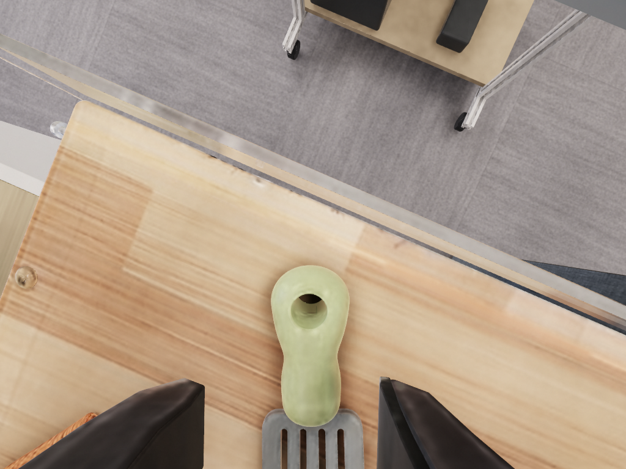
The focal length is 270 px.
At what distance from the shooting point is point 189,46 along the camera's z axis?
68.0 centimetres

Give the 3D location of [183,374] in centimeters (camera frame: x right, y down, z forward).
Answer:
(-4.5, 4.8, 9.3)

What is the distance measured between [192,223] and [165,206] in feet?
0.04

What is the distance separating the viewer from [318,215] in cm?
9.0

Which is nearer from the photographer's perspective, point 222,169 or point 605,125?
point 222,169

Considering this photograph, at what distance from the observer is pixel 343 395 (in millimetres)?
92

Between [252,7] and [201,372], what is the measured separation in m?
0.85

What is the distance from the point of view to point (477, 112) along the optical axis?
0.60 metres

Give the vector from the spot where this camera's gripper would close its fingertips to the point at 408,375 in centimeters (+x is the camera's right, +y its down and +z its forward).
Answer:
(3.8, 0.5, 2.9)

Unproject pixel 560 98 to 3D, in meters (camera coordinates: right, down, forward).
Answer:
(0.602, -0.333, 0.662)

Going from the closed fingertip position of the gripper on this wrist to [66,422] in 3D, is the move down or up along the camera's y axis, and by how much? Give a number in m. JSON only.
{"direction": "down", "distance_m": 0.024}

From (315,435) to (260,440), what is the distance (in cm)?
2.1

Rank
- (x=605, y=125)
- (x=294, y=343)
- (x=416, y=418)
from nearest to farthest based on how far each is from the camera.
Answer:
1. (x=416, y=418)
2. (x=294, y=343)
3. (x=605, y=125)

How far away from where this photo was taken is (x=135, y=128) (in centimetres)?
9.0

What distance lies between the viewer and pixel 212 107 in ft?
2.25

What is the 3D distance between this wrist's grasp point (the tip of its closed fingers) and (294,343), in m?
0.02

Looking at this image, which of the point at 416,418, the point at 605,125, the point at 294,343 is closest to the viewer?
the point at 416,418

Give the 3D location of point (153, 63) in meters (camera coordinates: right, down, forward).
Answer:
(-0.402, -0.432, 0.684)

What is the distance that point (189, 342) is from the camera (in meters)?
0.09

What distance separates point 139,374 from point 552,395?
0.14m

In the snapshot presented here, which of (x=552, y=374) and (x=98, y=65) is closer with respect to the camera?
(x=552, y=374)

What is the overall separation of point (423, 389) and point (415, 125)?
700 millimetres

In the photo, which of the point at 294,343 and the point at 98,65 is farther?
the point at 98,65

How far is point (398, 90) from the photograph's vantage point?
671 millimetres

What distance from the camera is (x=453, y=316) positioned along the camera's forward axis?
90 millimetres

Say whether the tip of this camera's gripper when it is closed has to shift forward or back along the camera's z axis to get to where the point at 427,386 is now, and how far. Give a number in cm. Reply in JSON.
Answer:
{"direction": "forward", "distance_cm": 2.9}
